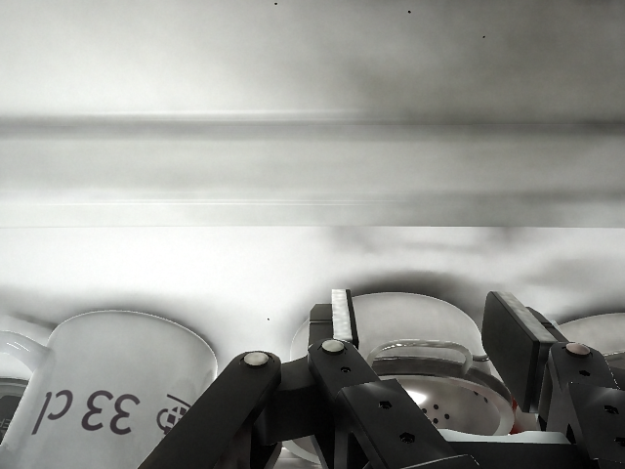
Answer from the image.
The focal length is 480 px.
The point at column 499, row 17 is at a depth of 4.7 inches.
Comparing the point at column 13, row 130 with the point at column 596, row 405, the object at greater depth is the point at column 13, row 130.
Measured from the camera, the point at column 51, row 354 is 8.1 inches away.
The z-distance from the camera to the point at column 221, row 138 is 5.5 inches.
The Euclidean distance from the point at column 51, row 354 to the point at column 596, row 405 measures 8.0 inches.
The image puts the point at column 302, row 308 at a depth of 8.5 inches.
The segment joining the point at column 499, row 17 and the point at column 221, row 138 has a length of 3.1 inches.
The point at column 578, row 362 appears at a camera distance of 4.5 inches.
